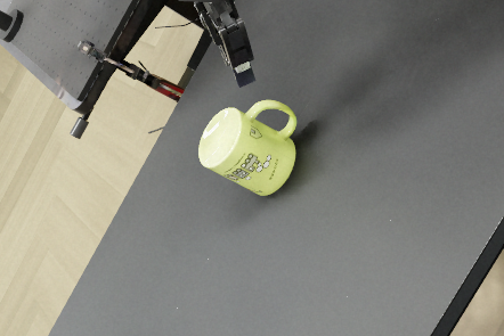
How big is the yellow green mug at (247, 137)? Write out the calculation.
True size ≈ 12.2 cm
Edges: (211, 119), (295, 161)
Size in pixels = sqrt((295 - 211)^2 + (161 - 119)^2) = 94 px
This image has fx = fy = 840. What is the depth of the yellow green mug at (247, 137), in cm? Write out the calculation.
Distance = focal length * true size / size in pixels = 840 * 12.2 / 94 = 109.0 cm
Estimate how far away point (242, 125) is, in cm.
103.2
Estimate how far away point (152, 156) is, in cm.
138.3
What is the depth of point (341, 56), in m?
1.087
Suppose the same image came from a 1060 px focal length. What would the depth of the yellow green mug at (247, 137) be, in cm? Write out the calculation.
Distance = focal length * true size / size in pixels = 1060 * 12.2 / 94 = 137.6 cm
